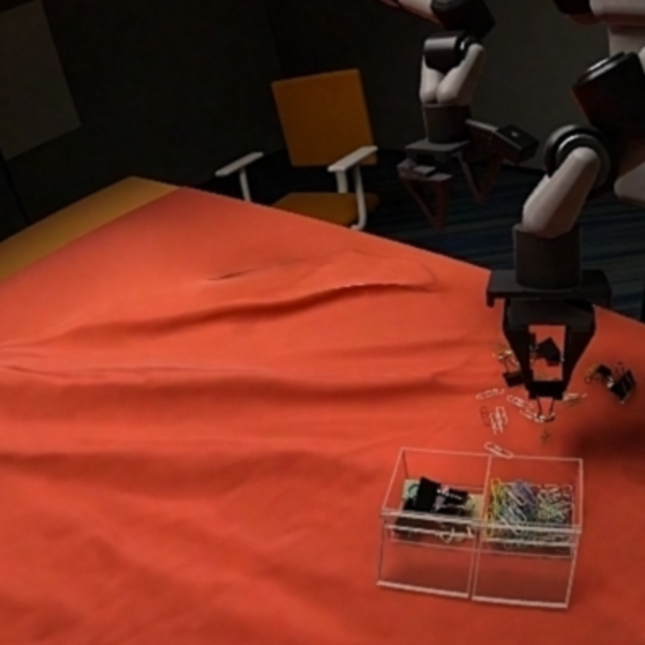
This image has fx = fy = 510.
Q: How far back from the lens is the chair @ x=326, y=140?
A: 2017 mm.
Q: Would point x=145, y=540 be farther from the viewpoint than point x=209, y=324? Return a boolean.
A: False
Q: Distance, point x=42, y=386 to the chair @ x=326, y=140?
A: 1656 mm.
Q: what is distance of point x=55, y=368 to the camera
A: 711 mm.
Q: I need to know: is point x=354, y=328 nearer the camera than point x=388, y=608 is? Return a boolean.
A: False
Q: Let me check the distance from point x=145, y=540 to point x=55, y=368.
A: 369 mm.
